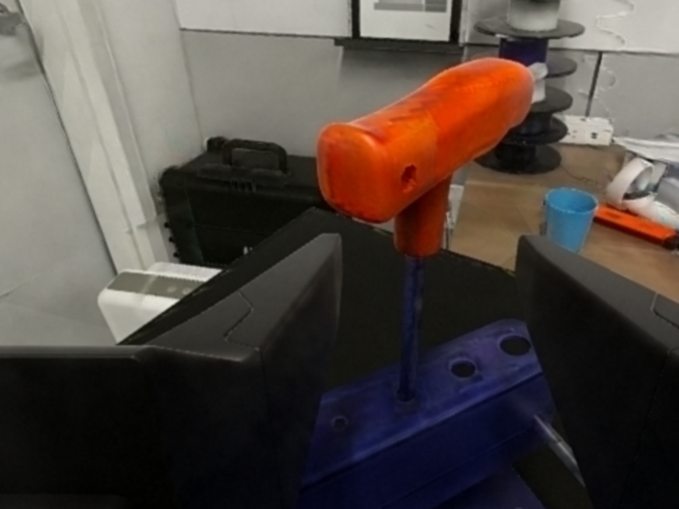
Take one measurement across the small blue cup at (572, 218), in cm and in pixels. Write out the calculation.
Real size ≈ 6.9 cm
Endpoints: (544, 208), (589, 225)
Size in the image = √((589 - 544)² + (225 - 208)²) = 48 px
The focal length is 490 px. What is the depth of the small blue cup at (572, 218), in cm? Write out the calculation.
Distance = focal length × real size / size in the image = 490 × 6.9 / 48 = 70.4 cm
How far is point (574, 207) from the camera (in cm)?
78.9
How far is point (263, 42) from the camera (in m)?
1.313
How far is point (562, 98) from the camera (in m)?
1.000
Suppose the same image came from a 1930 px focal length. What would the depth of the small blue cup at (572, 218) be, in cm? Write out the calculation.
Distance = focal length × real size / size in the image = 1930 × 6.9 / 48 = 277.4 cm
